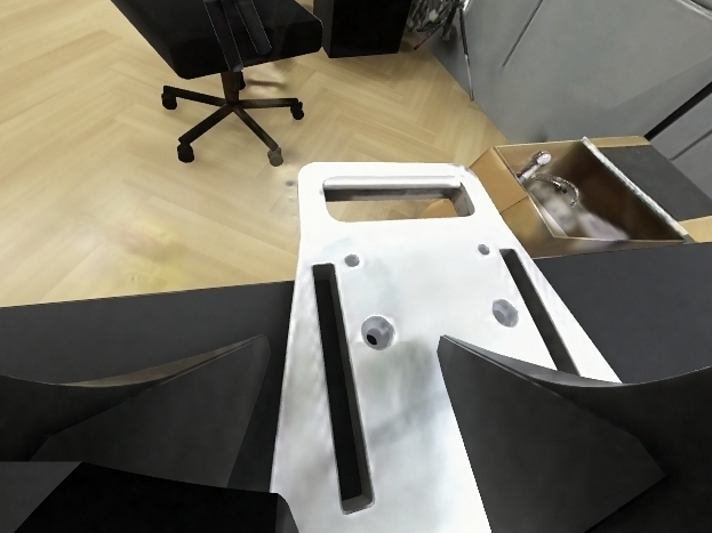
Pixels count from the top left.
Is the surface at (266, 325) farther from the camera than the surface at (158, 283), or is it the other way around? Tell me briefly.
Looks like the surface at (158, 283).
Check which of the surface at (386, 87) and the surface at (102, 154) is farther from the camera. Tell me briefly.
It's the surface at (386, 87).
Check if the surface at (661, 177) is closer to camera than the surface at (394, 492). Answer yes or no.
No
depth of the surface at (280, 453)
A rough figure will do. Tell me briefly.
11 cm, roughly.
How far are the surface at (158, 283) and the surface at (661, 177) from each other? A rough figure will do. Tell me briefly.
Around 134 cm, point to point.
